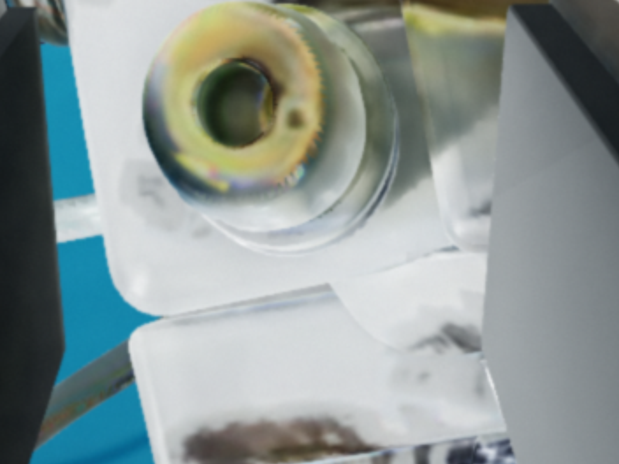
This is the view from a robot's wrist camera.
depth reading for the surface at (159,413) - 13.5 centimeters
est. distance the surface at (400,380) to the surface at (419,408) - 0.4 centimeters
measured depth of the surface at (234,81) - 9.3 centimeters
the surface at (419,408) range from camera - 13.3 centimeters
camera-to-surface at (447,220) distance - 11.6 centimeters
